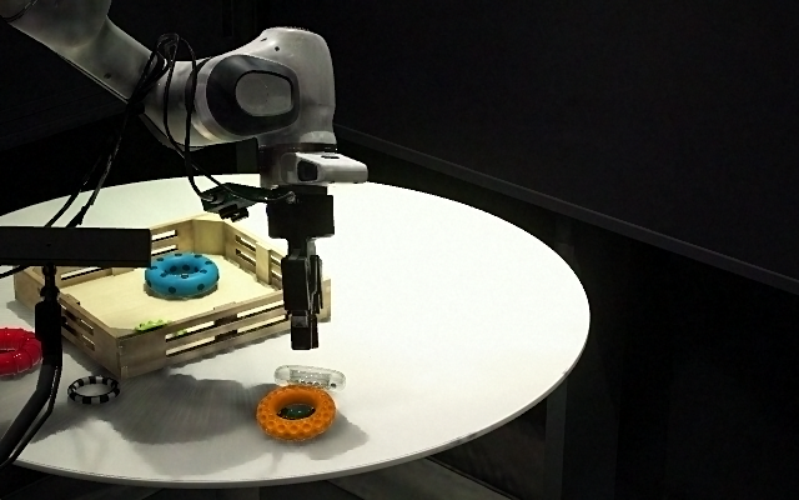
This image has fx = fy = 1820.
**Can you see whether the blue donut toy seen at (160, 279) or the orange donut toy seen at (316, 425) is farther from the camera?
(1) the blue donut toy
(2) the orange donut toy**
1

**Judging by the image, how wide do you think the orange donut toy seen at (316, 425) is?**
0.1 meters

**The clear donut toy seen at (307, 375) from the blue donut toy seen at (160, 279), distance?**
0.4 meters

